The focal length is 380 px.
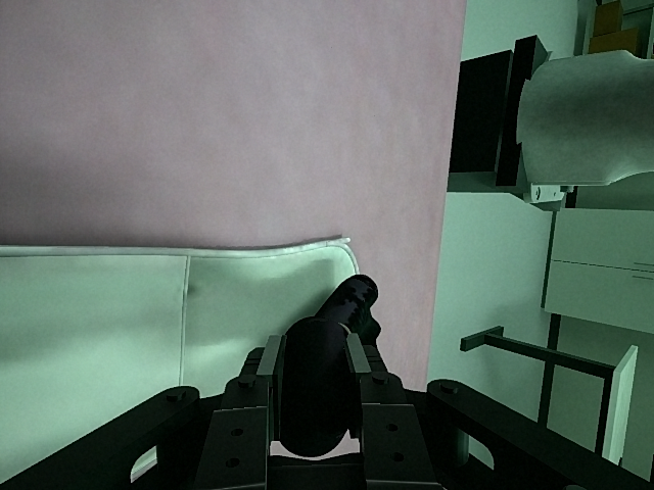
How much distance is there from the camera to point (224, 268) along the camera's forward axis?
0.186 meters

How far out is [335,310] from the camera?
0.642 feet

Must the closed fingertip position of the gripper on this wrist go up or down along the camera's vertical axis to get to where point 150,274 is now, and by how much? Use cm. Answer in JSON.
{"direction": "up", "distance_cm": 3.5}

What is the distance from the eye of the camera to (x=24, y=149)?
131 mm

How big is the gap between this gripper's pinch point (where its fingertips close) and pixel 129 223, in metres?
0.097

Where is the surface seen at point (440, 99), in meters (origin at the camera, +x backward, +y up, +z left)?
(-0.327, 0.127, -0.099)

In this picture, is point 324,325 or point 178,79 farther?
point 178,79

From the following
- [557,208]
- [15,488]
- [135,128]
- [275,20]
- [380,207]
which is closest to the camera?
[15,488]

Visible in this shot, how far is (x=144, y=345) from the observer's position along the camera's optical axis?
152 millimetres

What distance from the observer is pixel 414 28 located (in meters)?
0.288

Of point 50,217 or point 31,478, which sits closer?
point 31,478

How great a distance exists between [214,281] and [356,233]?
4.47 inches

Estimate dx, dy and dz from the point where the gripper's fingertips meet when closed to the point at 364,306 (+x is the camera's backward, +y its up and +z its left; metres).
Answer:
(-0.063, 0.012, -0.026)

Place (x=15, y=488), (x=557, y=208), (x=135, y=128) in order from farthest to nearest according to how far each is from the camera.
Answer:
(x=557, y=208) > (x=135, y=128) > (x=15, y=488)

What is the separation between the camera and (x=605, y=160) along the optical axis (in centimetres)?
39.2

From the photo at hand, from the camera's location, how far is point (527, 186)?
0.452 metres

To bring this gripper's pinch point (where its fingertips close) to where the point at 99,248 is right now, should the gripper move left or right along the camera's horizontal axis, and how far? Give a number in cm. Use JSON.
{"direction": "left", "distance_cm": 8.3}

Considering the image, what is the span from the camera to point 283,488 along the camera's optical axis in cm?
7.0

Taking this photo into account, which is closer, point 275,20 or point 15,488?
point 15,488

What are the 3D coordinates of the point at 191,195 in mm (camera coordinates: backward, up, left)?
(-176, 23, 63)

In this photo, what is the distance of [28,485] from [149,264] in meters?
0.097

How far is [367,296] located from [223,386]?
90mm

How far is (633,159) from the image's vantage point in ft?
1.251

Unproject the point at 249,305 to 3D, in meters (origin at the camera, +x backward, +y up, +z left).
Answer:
(-0.200, -0.032, 0.041)

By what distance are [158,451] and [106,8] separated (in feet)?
0.516

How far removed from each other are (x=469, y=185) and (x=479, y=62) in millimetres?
158

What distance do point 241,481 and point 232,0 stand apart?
198 mm
